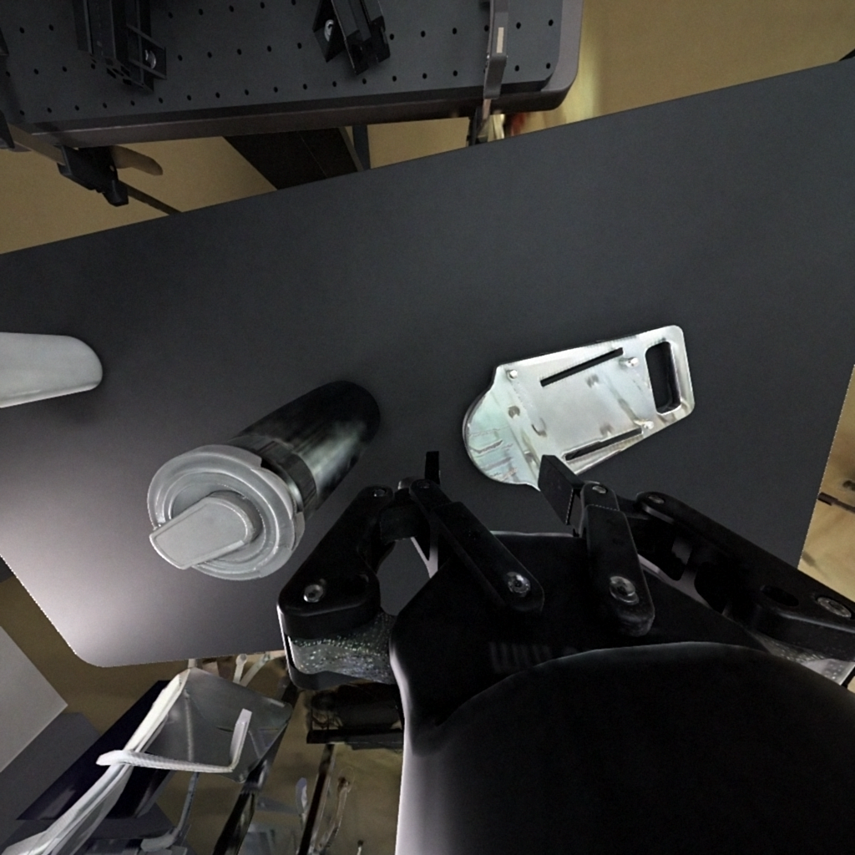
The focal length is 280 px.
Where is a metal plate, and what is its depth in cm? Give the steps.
Pixel: (618, 381)
Endpoints: (464, 439), (691, 387)
Size in pixels = sqrt((691 - 464)^2 + (439 - 387)^2) = 233 px
Real size ≈ 28.1 cm
Depth = focal length * real size / size in pixels = 280 * 28.1 / 233 = 33.8 cm
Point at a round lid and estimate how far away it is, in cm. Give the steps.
Pixel: (260, 528)
Endpoints: (147, 493), (303, 530)
Size in pixels = sqrt((303 - 147)^2 + (530 - 493)^2) = 160 px
Real size ≈ 8.9 cm
Depth = focal length * real size / size in pixels = 280 * 8.9 / 160 = 15.6 cm
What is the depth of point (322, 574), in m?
0.074
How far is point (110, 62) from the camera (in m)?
0.264
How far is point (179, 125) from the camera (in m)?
0.311
